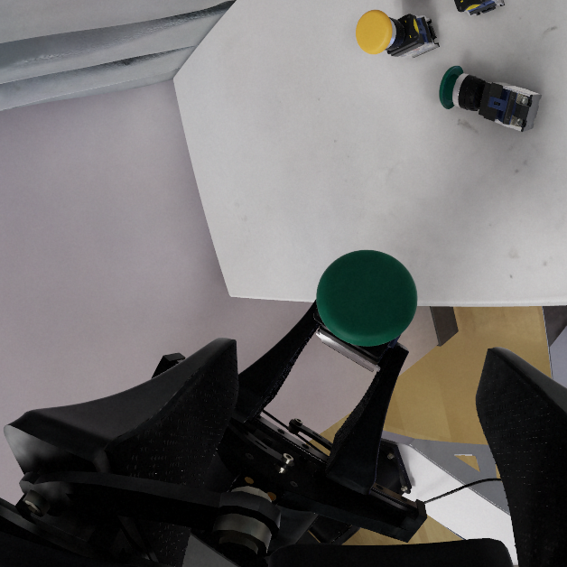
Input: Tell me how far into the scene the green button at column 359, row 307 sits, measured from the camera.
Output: roughly 14.7 cm
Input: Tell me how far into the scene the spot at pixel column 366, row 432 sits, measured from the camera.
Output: roughly 18.0 cm
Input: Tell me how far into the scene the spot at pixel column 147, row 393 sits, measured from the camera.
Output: roughly 8.5 cm
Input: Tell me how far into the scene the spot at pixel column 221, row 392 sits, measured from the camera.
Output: roughly 11.3 cm
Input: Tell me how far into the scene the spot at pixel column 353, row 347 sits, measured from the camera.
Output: roughly 18.5 cm
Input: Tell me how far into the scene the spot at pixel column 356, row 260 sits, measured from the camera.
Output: roughly 15.4 cm
